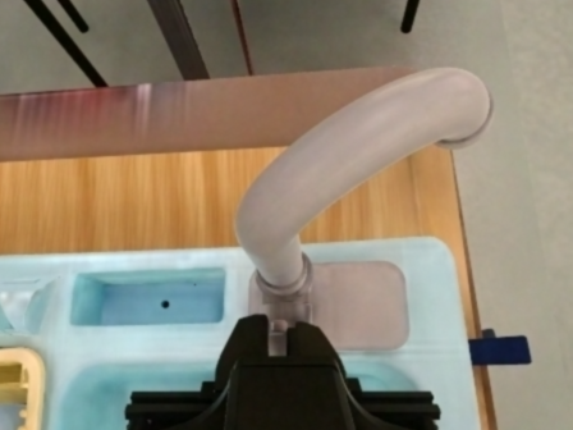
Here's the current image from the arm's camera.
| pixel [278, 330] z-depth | 18 centimetres. |
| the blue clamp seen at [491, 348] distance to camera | 28 centimetres. |
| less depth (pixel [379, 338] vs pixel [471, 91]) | Pixel [471, 91]. |
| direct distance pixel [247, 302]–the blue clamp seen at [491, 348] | 15 centimetres. |
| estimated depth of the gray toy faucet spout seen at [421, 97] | 11 centimetres. |
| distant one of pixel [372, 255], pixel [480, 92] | Pixel [372, 255]. |
